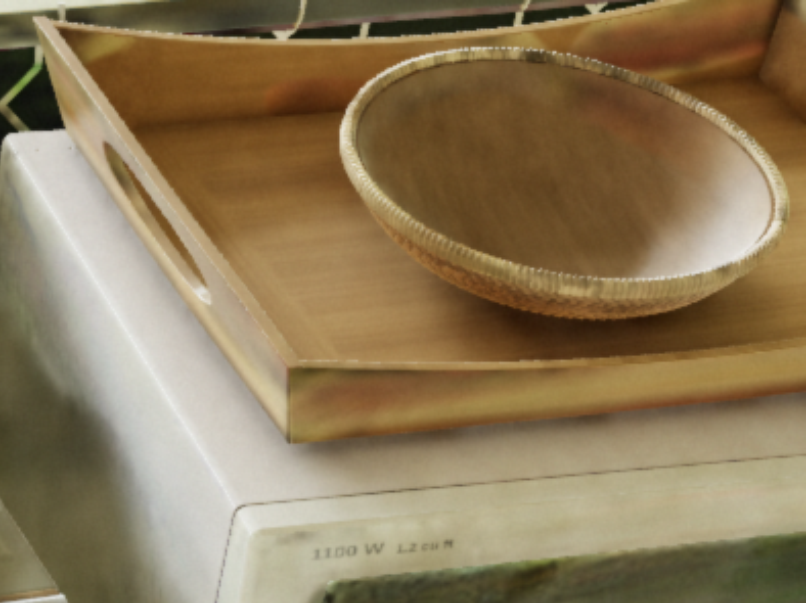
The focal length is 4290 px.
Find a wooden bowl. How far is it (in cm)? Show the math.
Position in the image: (453, 184)
Opposite edges: (340, 134), (781, 236)
Apparent span = √((781 - 340)² + (236 - 134)²) = 453 px
Physical span ≈ 24.5 cm
Depth = focal length × physical span / apparent span = 4290 × 24.5 / 453 = 232.0 cm
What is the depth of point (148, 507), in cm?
228.3
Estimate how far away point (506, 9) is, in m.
2.637
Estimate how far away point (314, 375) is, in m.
2.164
